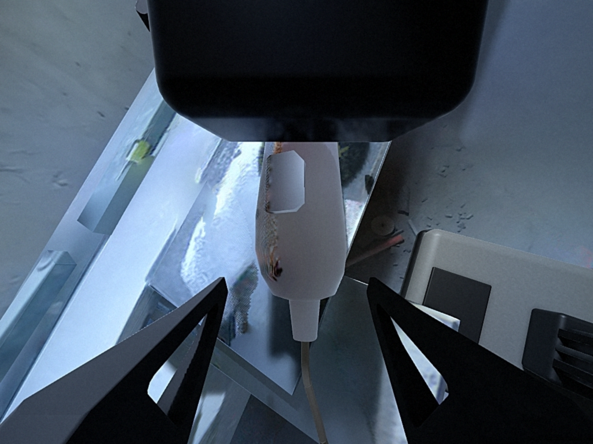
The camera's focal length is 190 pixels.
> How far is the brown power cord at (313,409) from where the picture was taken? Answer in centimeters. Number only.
12.5
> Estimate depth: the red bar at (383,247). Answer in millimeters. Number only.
837
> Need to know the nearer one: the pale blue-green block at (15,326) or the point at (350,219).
point at (350,219)
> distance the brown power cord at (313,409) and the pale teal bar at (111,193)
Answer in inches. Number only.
13.6
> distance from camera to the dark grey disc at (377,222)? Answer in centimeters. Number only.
87.8
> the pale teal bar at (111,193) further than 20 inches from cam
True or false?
False.
